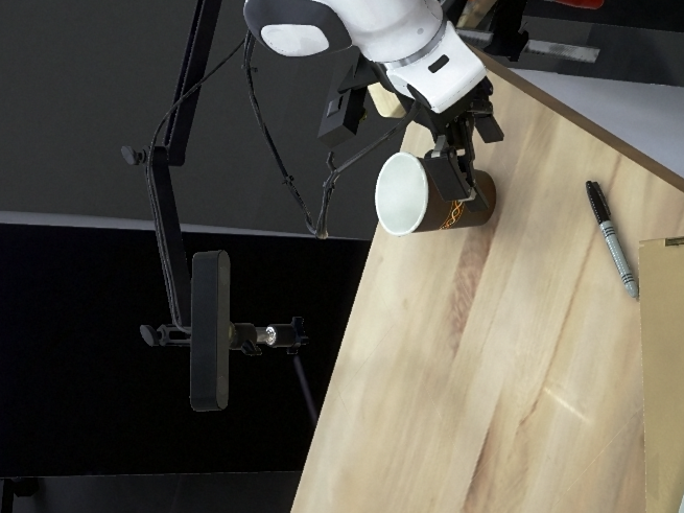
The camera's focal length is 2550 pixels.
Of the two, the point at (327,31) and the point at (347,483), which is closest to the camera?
The point at (327,31)
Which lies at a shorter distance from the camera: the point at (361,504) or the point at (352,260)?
The point at (361,504)
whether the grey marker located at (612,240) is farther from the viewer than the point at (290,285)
No
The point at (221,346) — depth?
2.73 meters
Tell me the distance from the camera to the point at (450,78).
2.39 meters
